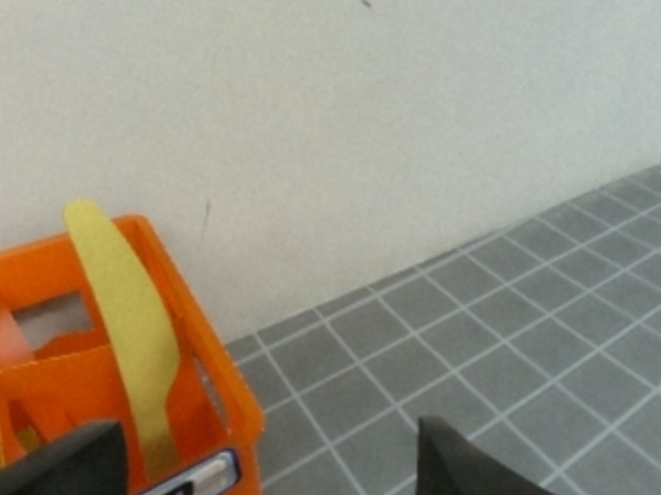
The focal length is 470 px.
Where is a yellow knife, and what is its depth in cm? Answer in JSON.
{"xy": [147, 338], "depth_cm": 17.0}
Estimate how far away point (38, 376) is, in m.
0.157
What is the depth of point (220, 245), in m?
0.295
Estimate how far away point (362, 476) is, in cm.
24.8
